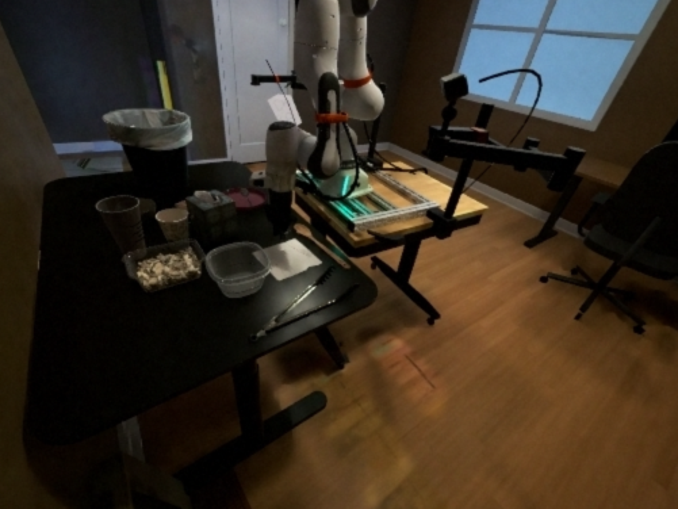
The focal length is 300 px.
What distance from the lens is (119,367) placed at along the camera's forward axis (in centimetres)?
62.5

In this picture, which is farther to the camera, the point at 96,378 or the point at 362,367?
the point at 362,367

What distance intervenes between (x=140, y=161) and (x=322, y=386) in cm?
120.5

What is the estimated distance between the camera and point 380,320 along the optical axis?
1.799 metres

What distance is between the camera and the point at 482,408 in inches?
55.83

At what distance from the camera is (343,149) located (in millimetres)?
1095

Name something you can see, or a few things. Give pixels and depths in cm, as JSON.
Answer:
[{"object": "tall cup", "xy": [115, 218], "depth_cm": 79.4}, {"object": "bin liner", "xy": [153, 129], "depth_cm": 105.3}, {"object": "paper cup", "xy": [176, 230], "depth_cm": 90.5}, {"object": "empty clear plastic bowl", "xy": [223, 261], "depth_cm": 86.6}, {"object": "white napkin", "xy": [294, 251], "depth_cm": 102.0}, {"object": "clear container", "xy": [136, 257], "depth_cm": 83.3}]

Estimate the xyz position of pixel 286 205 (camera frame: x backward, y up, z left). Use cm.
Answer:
(-91.7, 14.9, 15.9)

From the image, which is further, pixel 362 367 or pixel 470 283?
pixel 470 283

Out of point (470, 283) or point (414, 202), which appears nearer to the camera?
point (414, 202)

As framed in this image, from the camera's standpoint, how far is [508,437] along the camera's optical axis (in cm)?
131.9

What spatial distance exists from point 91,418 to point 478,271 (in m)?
2.341

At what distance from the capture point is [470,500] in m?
1.118

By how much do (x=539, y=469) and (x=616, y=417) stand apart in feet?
1.883

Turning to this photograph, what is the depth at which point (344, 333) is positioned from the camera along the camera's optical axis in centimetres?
168.7

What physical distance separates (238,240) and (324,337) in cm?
70.1

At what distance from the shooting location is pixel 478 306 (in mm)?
1992

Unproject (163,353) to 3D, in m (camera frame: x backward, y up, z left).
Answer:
(-0.661, -0.217, 0.383)
